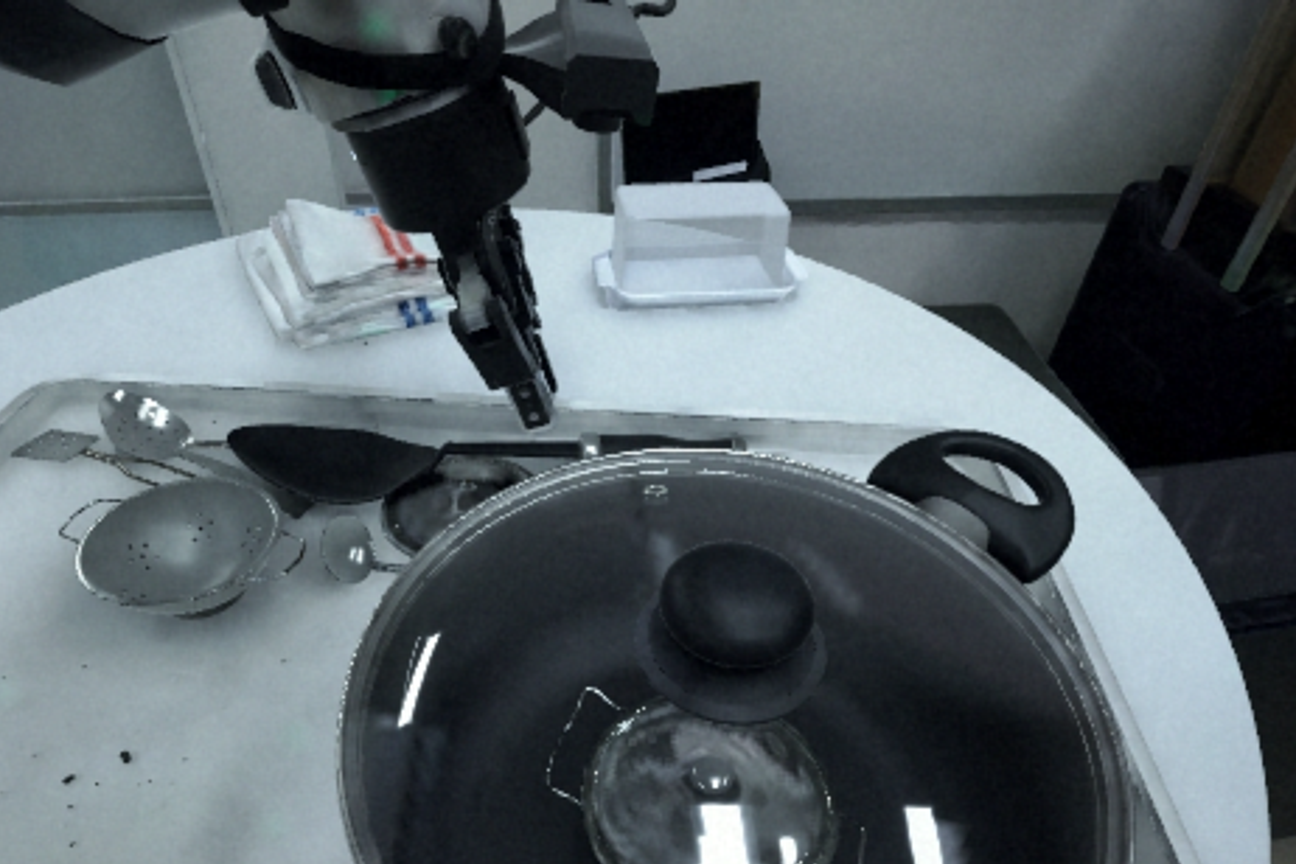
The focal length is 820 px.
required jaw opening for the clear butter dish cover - 9.3 cm
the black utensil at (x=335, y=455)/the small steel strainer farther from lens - the black utensil
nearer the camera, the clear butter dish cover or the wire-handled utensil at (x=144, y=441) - the wire-handled utensil
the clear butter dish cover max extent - 14.0 cm
